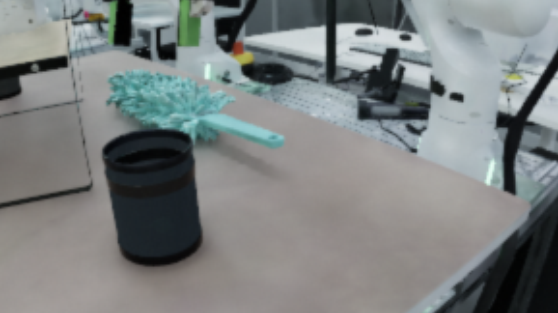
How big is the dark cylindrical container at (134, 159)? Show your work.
True span ≈ 12.6 cm
Edges: (144, 129), (161, 266)
Span in the image = √((161 − 144)² + (266 − 129)²) = 138 px
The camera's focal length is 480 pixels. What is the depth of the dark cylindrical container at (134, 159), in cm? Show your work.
Depth = focal length × true span / span in the image = 480 × 12.6 / 138 = 43.8 cm
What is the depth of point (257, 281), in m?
0.386
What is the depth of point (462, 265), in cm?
39.4
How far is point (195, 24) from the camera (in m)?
0.357
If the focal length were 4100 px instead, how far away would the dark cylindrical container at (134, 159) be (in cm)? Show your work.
Depth = focal length × true span / span in the image = 4100 × 12.6 / 138 = 374.3 cm
